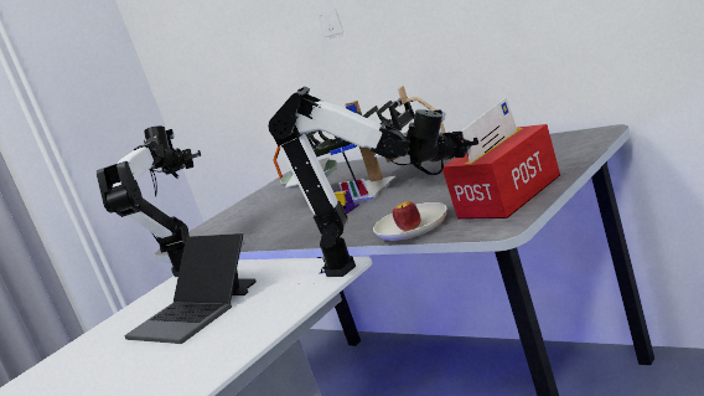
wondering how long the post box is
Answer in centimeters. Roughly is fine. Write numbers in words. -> thirty centimetres
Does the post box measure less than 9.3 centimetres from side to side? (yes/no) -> no
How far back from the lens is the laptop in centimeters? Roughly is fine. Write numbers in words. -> two hundred four centimetres
